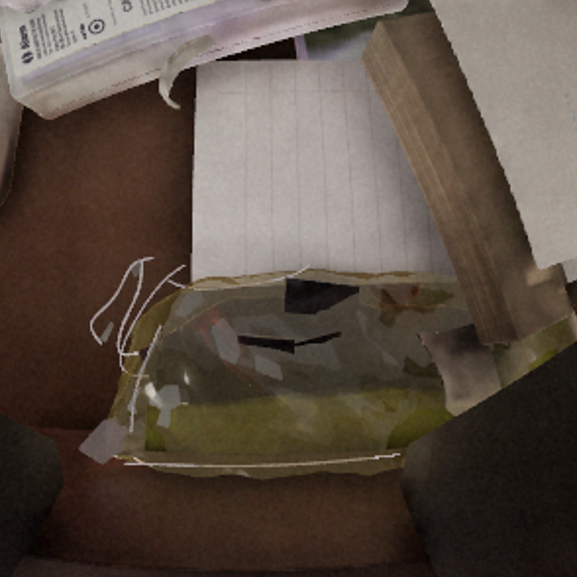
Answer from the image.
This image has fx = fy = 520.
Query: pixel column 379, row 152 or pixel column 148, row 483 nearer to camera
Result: Pixel column 148, row 483.
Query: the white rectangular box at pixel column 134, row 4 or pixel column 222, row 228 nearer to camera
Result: The white rectangular box at pixel column 134, row 4.
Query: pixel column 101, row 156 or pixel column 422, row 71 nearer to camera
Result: Pixel column 422, row 71.
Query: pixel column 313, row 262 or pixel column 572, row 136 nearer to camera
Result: Pixel column 572, row 136.
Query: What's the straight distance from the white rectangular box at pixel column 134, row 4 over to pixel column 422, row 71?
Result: 71 mm.
